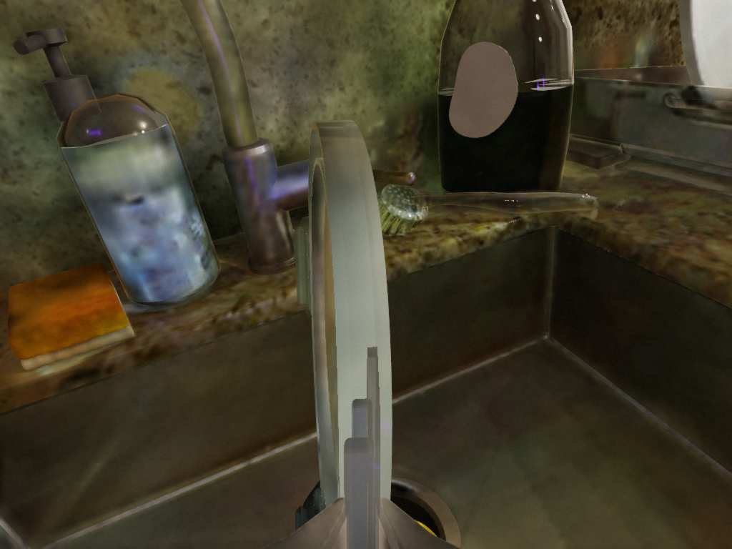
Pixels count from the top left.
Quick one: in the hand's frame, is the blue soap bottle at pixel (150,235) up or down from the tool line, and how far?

Down by 2.4 cm.

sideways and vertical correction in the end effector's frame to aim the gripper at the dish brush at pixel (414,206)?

Right by 4.6 cm / down by 2.8 cm.

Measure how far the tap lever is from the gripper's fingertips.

29.5 cm.

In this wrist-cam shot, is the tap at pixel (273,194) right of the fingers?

Nope.

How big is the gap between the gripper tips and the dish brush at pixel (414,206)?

35.3 cm.

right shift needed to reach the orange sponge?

Nope.

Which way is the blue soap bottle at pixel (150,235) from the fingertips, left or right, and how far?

Left by 16.0 cm.

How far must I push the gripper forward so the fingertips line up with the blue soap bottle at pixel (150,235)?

25.7 cm.

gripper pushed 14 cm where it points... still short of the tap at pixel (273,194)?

Yep.

